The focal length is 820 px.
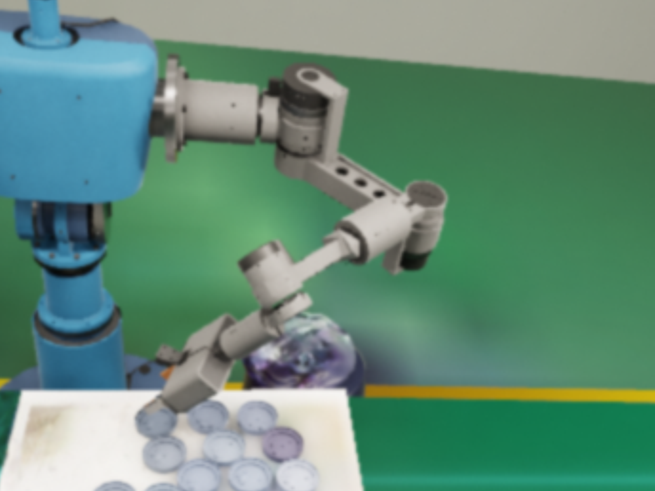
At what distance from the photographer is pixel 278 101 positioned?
51.92 inches

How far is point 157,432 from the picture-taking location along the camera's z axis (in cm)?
123.3

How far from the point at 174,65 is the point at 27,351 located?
4.572 feet

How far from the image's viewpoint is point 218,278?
2.723m

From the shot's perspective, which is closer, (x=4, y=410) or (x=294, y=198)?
(x=4, y=410)

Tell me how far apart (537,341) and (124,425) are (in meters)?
1.738

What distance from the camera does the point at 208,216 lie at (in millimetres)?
3000

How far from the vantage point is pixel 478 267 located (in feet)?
9.676

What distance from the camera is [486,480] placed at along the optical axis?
48.70 inches

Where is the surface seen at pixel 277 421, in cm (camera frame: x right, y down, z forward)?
(-7.9, 27.8, 127.0)

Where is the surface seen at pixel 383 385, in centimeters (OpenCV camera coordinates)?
(16.9, 42.0, 241.6)

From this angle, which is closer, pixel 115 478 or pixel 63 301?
pixel 115 478

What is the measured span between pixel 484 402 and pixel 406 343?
120.6 centimetres

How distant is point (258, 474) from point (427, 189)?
1.655 ft

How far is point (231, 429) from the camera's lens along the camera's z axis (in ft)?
4.136

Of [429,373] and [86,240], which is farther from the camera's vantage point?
[429,373]

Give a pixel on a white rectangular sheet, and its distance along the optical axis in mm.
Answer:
(46, 450), 1190 mm

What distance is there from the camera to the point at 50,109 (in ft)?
3.969
